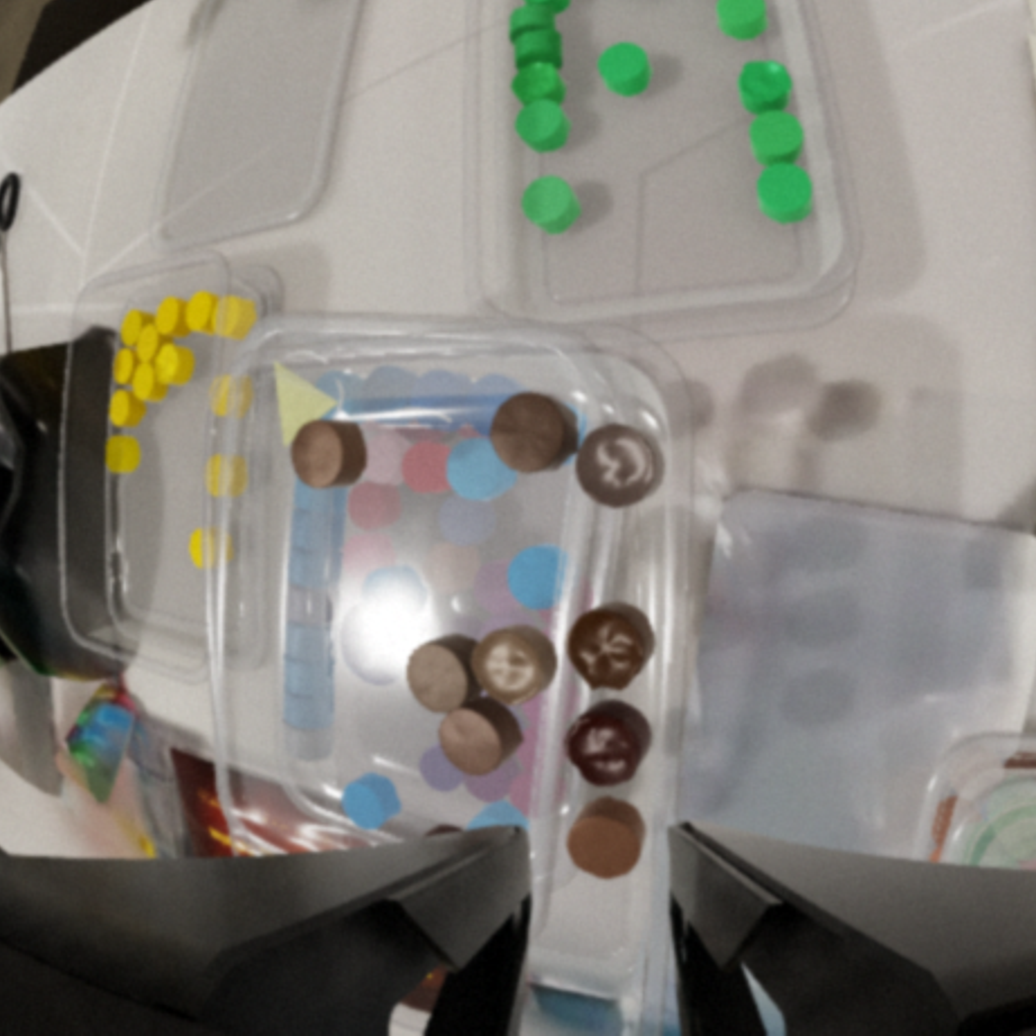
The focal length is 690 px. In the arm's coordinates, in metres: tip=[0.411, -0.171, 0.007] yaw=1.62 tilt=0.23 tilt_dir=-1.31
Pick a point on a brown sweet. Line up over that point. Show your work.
Brown sweet: pixel (621, 735)
Where the gripper would land: (656, 767)
Offset right in the picture ≈ -0.010 m
Offset up in the picture ≈ 0.002 m
Picture right, in the arm's axes = (cos(yaw), sin(yaw)) = (cos(1.62), sin(1.62)) = (-0.049, 0.999)
Picture up, in the arm's axes = (-sin(yaw), cos(yaw)) = (-0.999, -0.049)
Move = offset right · picture right + offset up · picture up = -0.010 · (-0.049, 0.999) + 0.002 · (-0.999, -0.049) = (-0.002, -0.010) m
Target = tip + move = (0.411, -0.171) + (-0.002, -0.010) = (0.409, -0.181) m
Distance to move = √((-0.002)² + (-0.010)²) = 0.010 m
Already lined up (within 0.02 m)? 0.010 < 0.02, so yes
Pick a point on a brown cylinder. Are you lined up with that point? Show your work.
Brown cylinder: pixel (338, 455)
Where the gripper would land: (656, 767)
Offset right in the picture ≈ -0.081 m
Offset up in the picture ≈ 0.064 m
Picture right, in the arm's axes = (cos(yaw), sin(yaw)) = (cos(1.62), sin(1.62)) = (-0.049, 0.999)
Picture up, in the arm's axes = (-sin(yaw), cos(yaw)) = (-0.999, -0.049)
Move = offset right · picture right + offset up · picture up = -0.081 · (-0.049, 0.999) + 0.064 · (-0.999, -0.049) = (-0.060, -0.084) m
Target = tip + move = (0.411, -0.171) + (-0.060, -0.084) = (0.351, -0.255) m
Distance to move = √((-0.060)² + (-0.084)²) = 0.103 m
Lined up (within 0.02 m)? 0.103 ≥ 0.02, so no
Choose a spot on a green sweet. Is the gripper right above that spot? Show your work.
Green sweet: pixel (632, 79)
Where the gripper would land: (656, 767)
Offset right in the picture ≈ -0.020 m
Offset up in the picture ≈ 0.195 m
Picture right, in the arm's axes = (cos(yaw), sin(yaw)) = (cos(1.62), sin(1.62)) = (-0.049, 0.999)
Picture up, in the arm's axes = (-sin(yaw), cos(yaw)) = (-0.999, -0.049)
Move = offset right · picture right + offset up · picture up = -0.020 · (-0.049, 0.999) + 0.195 · (-0.999, -0.049) = (-0.194, -0.030) m
Target = tip + move = (0.411, -0.171) + (-0.194, -0.030) = (0.217, -0.201) m
Distance to move = √((-0.194)² + (-0.030)²) = 0.196 m
Lined up (within 0.02 m)? 0.196 ≥ 0.02, so no
